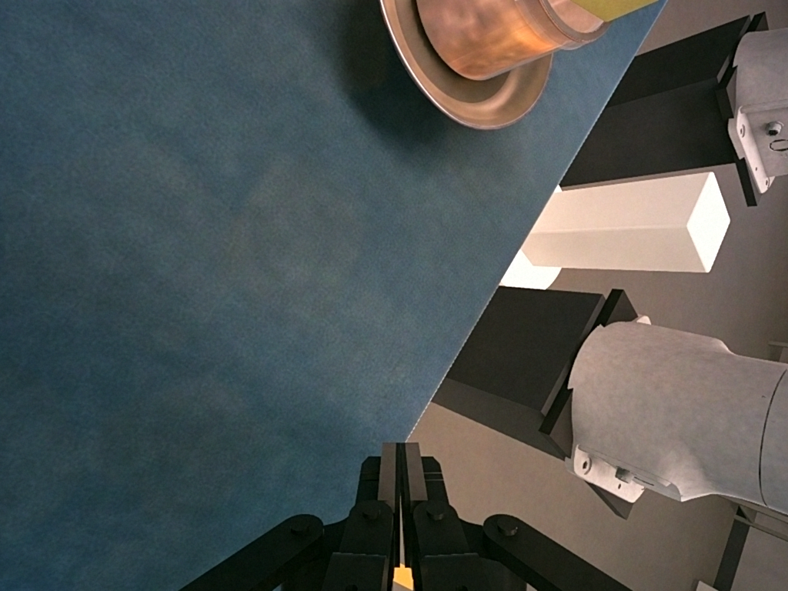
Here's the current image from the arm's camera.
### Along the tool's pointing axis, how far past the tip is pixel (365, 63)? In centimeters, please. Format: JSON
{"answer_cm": 13.5}

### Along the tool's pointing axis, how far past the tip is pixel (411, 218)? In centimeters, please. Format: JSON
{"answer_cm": 15.0}

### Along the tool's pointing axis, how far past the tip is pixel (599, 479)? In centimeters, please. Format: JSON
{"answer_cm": 25.5}

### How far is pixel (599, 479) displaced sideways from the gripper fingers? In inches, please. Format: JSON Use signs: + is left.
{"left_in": -8.1}

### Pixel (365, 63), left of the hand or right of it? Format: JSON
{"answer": "left"}

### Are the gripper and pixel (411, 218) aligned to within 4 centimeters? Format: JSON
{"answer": false}

